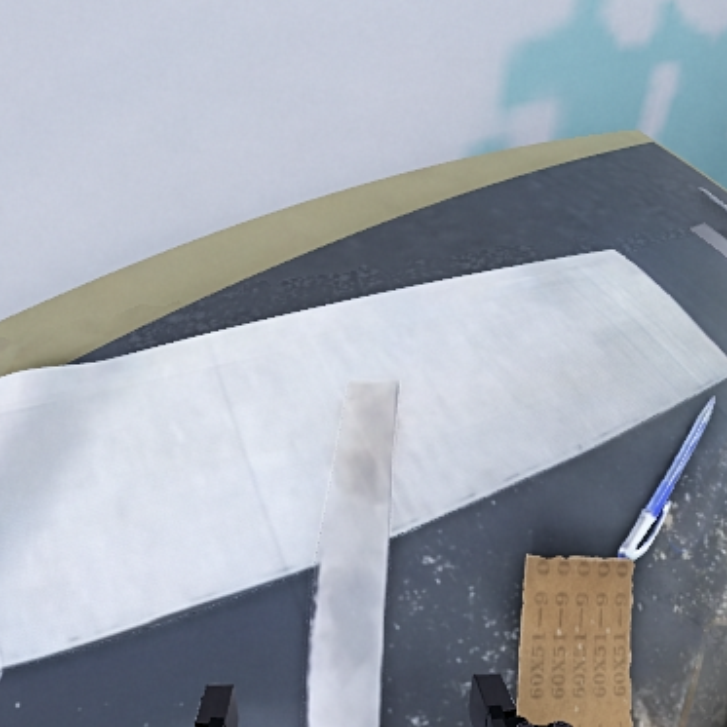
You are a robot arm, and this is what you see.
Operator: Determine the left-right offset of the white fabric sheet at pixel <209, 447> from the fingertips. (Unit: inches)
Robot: Something like 3.0 inches to the left.
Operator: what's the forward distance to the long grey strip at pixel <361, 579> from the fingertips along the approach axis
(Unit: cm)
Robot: Approximately 11.8 centimeters.
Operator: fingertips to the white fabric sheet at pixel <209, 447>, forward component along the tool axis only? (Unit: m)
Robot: I'd say 0.182 meters.
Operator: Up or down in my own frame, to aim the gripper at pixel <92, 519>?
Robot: You'd move down.
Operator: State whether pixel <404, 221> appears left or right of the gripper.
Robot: I'd say right.
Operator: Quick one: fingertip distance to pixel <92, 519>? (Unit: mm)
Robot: It's 207 millimeters.
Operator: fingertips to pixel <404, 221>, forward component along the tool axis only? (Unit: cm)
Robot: Still 33.4 centimeters.
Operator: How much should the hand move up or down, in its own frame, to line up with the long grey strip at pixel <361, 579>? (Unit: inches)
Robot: It's 1.0 inches down.
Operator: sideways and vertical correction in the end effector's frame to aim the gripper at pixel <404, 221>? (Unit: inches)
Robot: Shift 2.1 inches to the right and 6.4 inches up.
